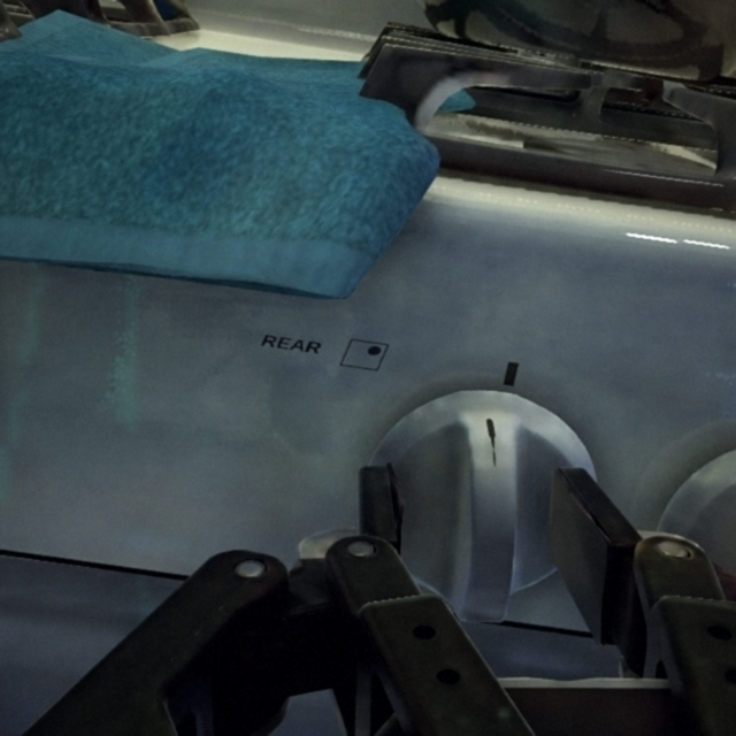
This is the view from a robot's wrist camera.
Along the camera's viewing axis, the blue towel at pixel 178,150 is 15.3 centimetres out.
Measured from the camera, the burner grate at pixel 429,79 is 23.2 centimetres away.
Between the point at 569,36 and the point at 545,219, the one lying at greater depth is the point at 569,36.
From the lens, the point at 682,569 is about 11.8 centimetres away.
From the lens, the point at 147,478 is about 19.4 centimetres away.
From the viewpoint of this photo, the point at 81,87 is 15.9 centimetres away.
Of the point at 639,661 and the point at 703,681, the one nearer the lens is the point at 703,681.
